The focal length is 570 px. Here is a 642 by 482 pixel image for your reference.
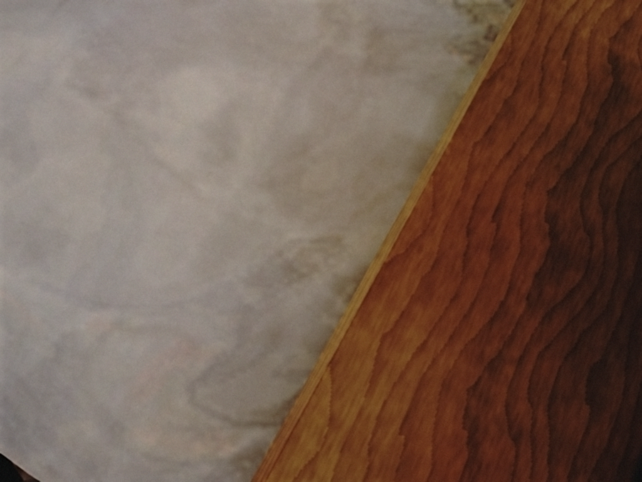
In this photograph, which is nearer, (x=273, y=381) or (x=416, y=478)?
(x=416, y=478)

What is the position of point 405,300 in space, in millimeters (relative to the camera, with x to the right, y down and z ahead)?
(22, 16, 148)

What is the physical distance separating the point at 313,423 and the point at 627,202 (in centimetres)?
11.5

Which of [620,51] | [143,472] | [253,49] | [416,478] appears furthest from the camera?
[253,49]

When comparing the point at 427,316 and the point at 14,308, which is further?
the point at 14,308

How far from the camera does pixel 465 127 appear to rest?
0.167 m

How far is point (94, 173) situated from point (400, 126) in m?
0.130

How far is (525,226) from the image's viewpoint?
162 mm

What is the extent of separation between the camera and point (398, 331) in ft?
0.478

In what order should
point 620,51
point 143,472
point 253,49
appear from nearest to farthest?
1. point 620,51
2. point 143,472
3. point 253,49

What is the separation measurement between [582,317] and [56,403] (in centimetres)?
18.0

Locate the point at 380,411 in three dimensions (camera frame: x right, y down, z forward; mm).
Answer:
(14, 42, 139)

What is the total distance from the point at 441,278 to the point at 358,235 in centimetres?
8.7

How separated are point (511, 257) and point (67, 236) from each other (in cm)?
15.5

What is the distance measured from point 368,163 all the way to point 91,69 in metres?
0.117

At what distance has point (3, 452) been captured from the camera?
22.4cm

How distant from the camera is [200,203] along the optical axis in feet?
0.733

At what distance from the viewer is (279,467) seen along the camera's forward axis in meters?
0.131

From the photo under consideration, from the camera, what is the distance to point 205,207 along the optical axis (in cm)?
22.4

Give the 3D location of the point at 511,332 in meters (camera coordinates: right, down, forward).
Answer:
(0.051, 0.025, 0.152)

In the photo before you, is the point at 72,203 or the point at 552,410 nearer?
the point at 552,410

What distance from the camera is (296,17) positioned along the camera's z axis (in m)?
0.247

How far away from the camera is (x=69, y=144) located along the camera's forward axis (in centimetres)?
21.6
